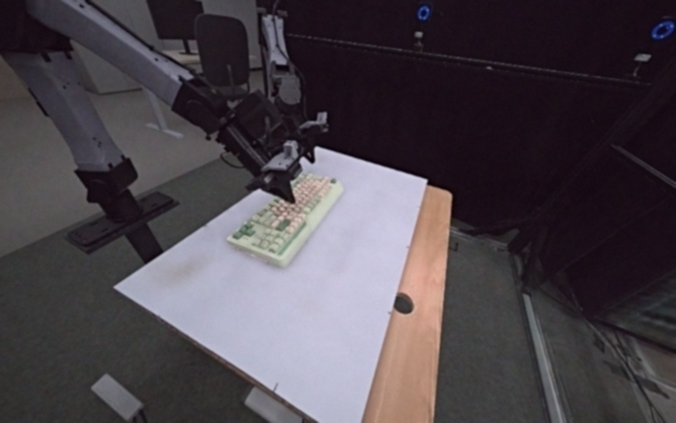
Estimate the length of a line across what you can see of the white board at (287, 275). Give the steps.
Real span ≈ 50.2 cm
Edge pixels: (178, 243), (392, 307)
Span in pixels = √((392 - 178)² + (307 - 243)²) = 223 px
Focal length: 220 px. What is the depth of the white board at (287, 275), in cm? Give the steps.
Distance = focal length · real span / span in pixels = 220 · 50.2 / 223 = 49.5 cm
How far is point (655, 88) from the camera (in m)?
0.902
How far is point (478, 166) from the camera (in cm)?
158.2
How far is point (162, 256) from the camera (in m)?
0.489
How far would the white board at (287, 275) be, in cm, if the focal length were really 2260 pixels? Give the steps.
Distance = focal length · real span / span in pixels = 2260 · 50.2 / 223 = 508.8 cm
